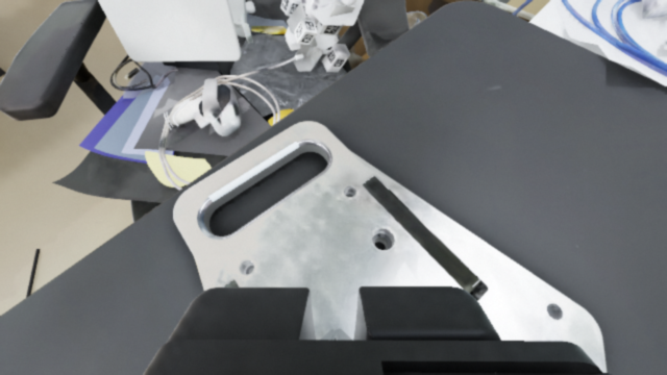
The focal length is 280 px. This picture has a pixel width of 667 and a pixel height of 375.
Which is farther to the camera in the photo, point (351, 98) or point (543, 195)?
point (351, 98)

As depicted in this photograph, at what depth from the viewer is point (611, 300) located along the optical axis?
0.584ft

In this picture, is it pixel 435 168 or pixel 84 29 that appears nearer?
pixel 435 168

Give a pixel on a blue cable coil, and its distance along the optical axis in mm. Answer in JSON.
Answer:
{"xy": [627, 47], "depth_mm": 303}

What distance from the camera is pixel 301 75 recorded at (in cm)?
58.0

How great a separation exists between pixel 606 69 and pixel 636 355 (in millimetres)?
253

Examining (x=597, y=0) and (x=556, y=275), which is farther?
(x=597, y=0)

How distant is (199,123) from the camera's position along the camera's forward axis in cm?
49.6

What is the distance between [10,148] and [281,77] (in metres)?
1.328

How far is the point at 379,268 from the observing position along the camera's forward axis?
16.9cm

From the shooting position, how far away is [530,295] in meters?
0.161

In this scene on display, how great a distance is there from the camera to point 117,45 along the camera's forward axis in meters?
1.436

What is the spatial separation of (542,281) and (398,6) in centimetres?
52.3

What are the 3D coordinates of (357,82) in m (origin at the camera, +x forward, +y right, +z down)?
(0.269, 0.023, -0.099)

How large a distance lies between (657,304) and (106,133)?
2.338ft

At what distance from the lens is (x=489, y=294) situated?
0.162 m

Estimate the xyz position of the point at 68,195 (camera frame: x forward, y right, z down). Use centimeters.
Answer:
(104.4, -97.3, 2.9)

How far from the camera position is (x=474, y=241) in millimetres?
176
